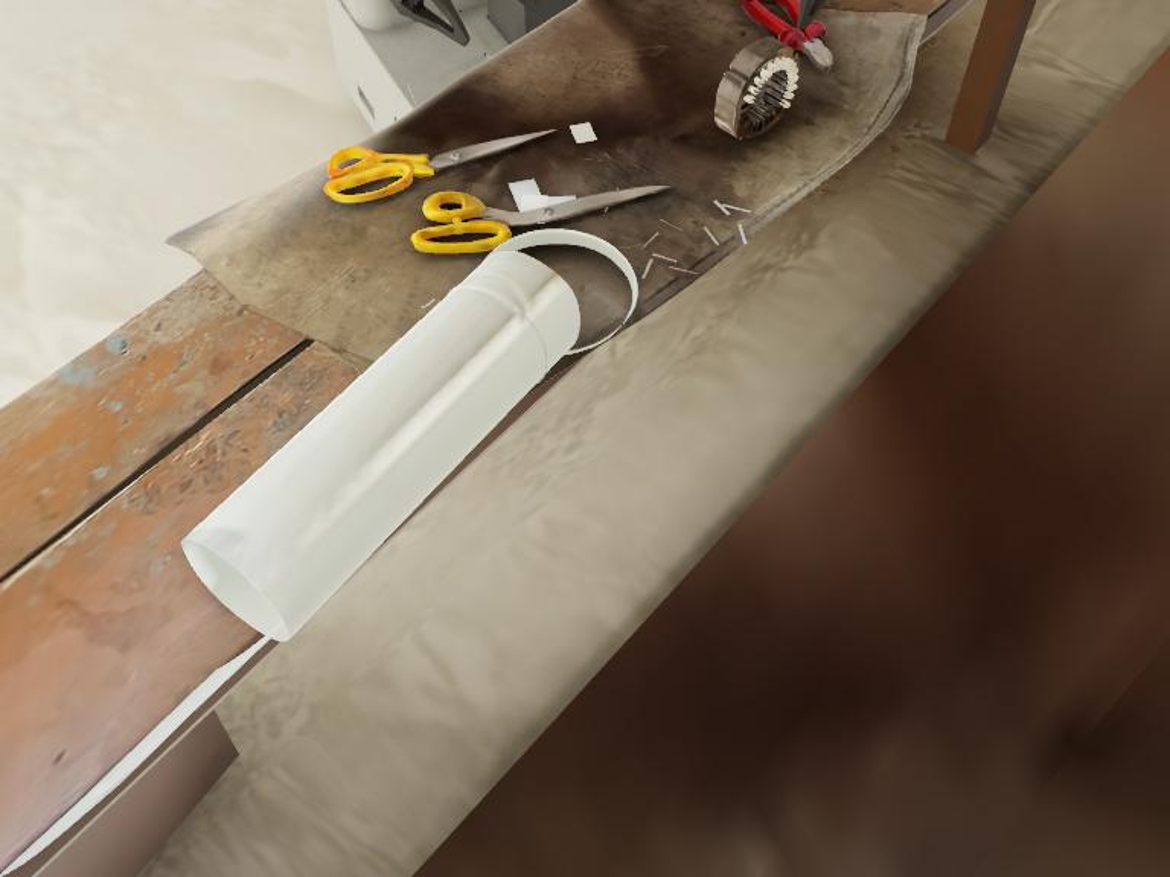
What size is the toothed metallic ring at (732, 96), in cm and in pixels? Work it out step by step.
Actual size ≈ 10.0 cm
Edges: (728, 133), (786, 45)
Size in the image = √((786 - 728)² + (133 - 45)²) = 105 px
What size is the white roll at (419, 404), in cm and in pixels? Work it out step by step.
Actual size ≈ 36.2 cm
Edges: (222, 602), (554, 271)
Size in the image = √((554 - 222)² + (602 - 271)²) = 469 px
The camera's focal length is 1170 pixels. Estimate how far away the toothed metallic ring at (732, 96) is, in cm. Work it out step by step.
Depth = focal length × actual size / size in the image = 1170 × 10.0 / 105 = 111.4 cm
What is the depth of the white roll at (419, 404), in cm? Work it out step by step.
Depth = focal length × actual size / size in the image = 1170 × 36.2 / 469 = 90.3 cm
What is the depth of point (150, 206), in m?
1.860
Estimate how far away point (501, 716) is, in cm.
132.7
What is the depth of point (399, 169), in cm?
117.5
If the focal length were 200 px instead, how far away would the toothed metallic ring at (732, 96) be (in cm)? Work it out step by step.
Depth = focal length × actual size / size in the image = 200 × 10.0 / 105 = 19.0 cm
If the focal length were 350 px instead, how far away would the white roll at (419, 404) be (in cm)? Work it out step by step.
Depth = focal length × actual size / size in the image = 350 × 36.2 / 469 = 27.0 cm
